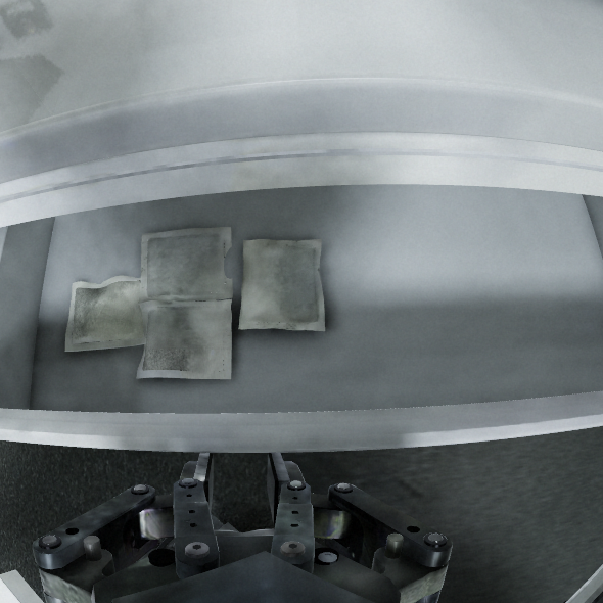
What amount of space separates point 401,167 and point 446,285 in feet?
0.392

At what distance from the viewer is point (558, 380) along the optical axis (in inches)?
11.99

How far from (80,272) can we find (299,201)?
0.666 ft

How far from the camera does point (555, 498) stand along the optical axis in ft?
2.947

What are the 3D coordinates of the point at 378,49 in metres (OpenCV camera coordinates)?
(0.037, -0.110, 0.165)

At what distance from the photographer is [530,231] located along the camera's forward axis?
0.349 meters

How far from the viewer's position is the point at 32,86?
0.169 m

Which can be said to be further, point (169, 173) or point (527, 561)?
point (527, 561)

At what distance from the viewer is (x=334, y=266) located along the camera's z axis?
0.338 meters

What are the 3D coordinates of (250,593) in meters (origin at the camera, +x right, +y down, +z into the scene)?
(-0.007, 0.049, 0.060)

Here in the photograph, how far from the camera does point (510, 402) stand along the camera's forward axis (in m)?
0.186

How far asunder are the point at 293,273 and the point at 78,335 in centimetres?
18.3

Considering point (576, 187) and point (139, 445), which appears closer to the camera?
point (139, 445)

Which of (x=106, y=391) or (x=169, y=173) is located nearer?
(x=169, y=173)

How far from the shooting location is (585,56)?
0.171 m

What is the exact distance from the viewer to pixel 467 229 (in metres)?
0.349

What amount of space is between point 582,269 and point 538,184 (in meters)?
0.129
